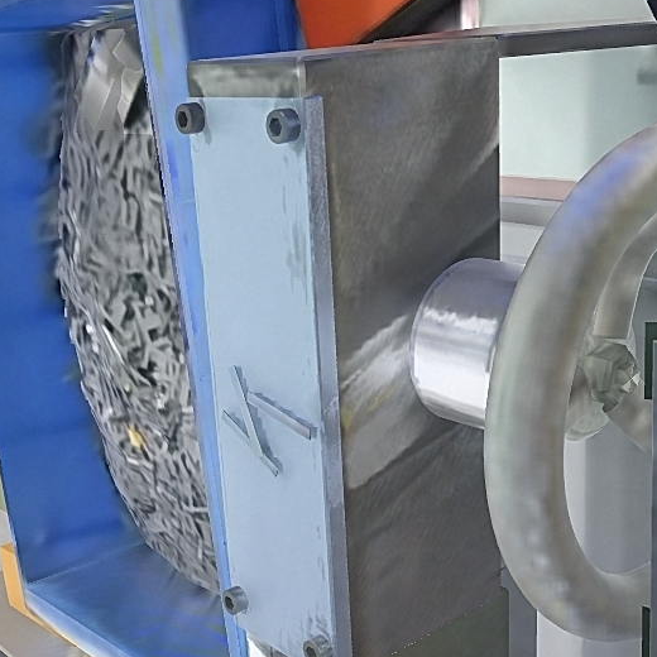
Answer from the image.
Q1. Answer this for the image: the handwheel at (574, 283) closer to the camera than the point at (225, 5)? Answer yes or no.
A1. Yes

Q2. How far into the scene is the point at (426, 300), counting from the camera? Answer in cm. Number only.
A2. 27

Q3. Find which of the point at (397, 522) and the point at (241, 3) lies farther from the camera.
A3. point at (241, 3)

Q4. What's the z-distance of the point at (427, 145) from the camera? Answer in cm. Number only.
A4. 26

